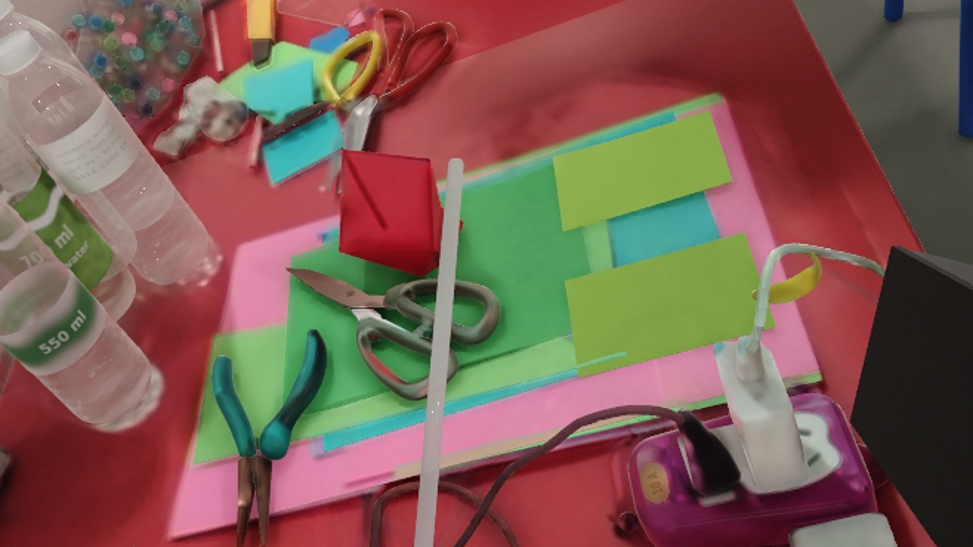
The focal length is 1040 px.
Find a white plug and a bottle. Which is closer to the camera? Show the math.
White plug: pixel (771, 450), depth ≈ 43.4 cm
Bottle: pixel (89, 158), depth ≈ 72.3 cm
Compare the depths: 43.4 < 72.3
Closer: white plug
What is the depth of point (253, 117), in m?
0.94
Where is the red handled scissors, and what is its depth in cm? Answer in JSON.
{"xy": [408, 40], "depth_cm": 90.4}
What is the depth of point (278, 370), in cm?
68.5
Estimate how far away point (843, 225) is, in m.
0.58
